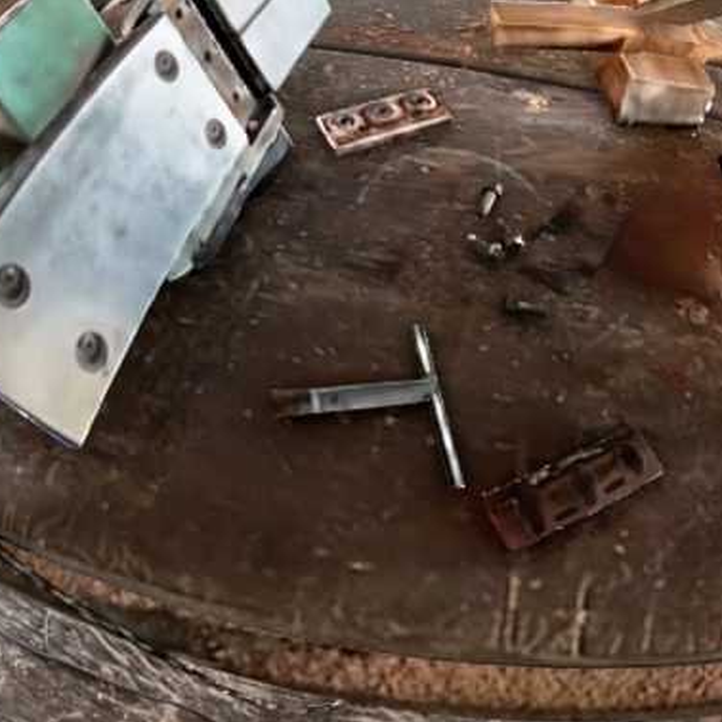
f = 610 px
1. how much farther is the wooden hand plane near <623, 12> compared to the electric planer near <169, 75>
10.2 cm
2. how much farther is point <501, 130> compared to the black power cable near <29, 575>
7.4 cm
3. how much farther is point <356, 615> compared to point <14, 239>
5.2 cm
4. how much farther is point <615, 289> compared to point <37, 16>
12.0 cm
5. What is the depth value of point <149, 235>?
24.7 cm
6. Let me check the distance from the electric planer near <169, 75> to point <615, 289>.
26.0 cm
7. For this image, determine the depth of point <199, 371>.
29.6 cm
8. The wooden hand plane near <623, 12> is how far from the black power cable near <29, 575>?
53.1 cm
